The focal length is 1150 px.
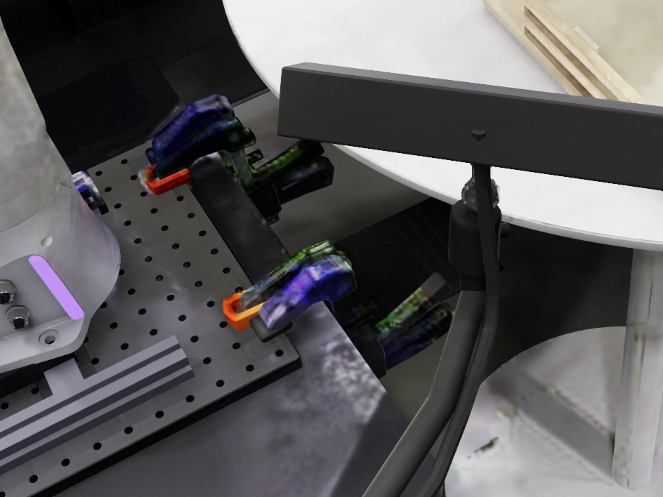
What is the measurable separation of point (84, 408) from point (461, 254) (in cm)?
40.9

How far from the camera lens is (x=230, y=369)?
0.883 metres

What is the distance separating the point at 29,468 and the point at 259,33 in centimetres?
41.8

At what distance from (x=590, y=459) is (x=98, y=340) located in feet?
3.784

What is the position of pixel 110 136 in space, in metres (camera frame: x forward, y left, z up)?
(1.107, 0.212, 0.108)

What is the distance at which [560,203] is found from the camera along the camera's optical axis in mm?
823

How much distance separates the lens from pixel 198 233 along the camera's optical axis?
0.985 m

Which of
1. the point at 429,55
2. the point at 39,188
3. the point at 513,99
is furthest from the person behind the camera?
the point at 429,55

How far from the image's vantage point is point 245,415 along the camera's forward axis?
0.869 meters

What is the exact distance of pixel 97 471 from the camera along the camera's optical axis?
0.852 metres

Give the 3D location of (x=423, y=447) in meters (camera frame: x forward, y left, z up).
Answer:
(0.507, -0.040, -0.088)

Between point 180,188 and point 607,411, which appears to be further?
point 607,411

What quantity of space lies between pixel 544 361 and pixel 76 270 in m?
1.289

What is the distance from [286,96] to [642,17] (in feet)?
1.797

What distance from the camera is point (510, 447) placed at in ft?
6.243

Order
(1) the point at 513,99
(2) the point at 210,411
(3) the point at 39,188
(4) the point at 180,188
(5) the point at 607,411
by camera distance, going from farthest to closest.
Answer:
(5) the point at 607,411 > (4) the point at 180,188 > (2) the point at 210,411 > (3) the point at 39,188 > (1) the point at 513,99

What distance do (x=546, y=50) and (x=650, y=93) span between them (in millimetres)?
89

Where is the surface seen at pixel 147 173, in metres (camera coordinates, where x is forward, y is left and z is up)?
(1.030, 0.164, 0.067)

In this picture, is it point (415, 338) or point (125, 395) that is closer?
point (125, 395)

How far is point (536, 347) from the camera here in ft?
6.672

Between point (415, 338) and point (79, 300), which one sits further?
point (415, 338)

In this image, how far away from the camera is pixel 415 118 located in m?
0.478

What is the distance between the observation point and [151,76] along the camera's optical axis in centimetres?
115.9
